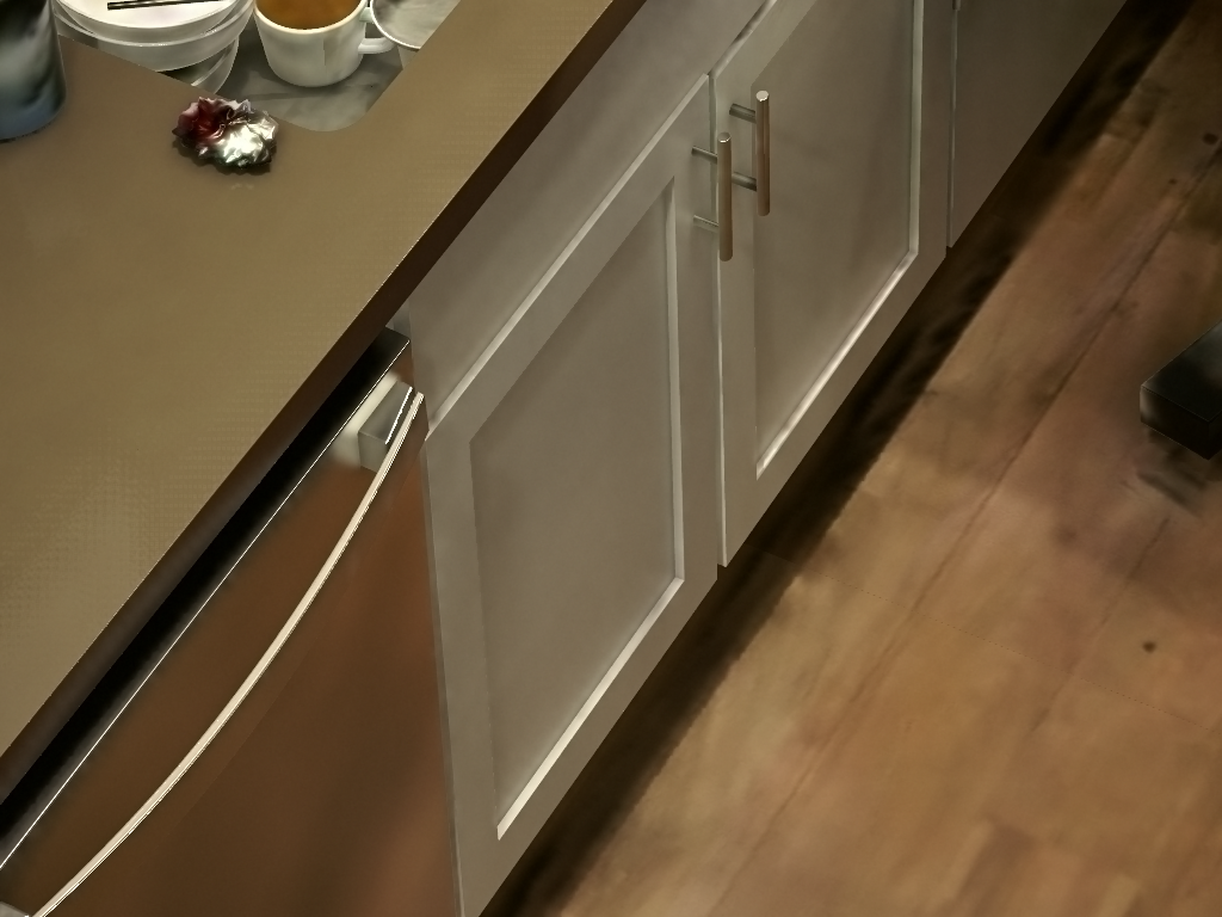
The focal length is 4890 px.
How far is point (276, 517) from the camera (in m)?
3.25
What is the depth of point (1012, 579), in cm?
429.9
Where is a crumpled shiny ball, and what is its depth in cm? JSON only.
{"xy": [228, 129], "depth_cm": 333.9}
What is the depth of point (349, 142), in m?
3.36
